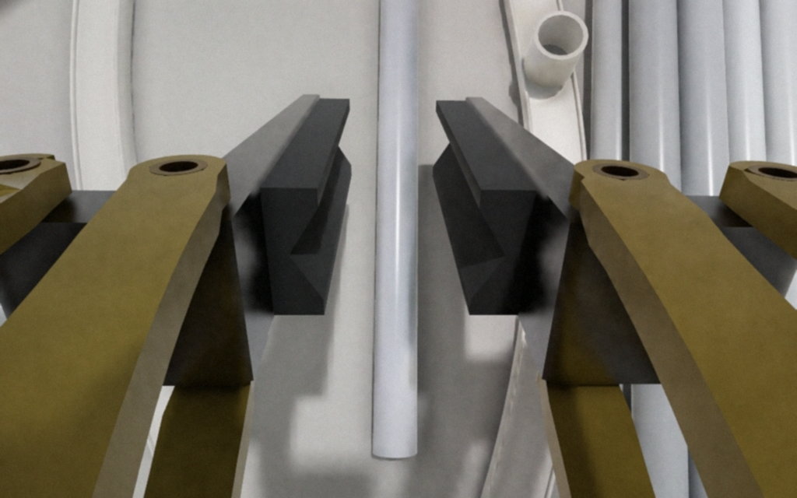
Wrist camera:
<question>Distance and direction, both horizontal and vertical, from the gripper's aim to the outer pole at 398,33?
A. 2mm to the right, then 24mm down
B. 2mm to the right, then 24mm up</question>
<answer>B</answer>
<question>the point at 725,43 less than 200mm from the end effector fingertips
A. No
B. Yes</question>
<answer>B</answer>
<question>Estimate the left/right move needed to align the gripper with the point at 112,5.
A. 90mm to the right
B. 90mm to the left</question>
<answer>B</answer>
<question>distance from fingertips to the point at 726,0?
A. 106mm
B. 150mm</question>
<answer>A</answer>
